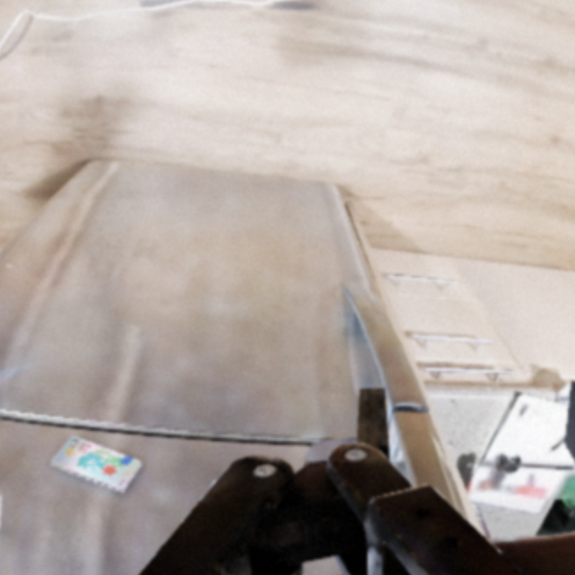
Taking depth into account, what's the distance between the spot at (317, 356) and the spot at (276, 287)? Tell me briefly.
~219 mm
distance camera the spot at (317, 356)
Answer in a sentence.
That's 844 mm.
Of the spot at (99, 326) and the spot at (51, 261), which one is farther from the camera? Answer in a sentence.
The spot at (51, 261) is the farther one.
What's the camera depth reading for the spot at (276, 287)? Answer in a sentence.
Its depth is about 1028 mm.
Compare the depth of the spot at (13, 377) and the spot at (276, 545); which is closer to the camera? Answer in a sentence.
I'd say the spot at (276, 545).
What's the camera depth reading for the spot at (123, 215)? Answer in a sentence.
The spot at (123, 215) sits about 1255 mm away.
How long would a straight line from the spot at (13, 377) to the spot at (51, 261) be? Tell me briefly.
357 mm
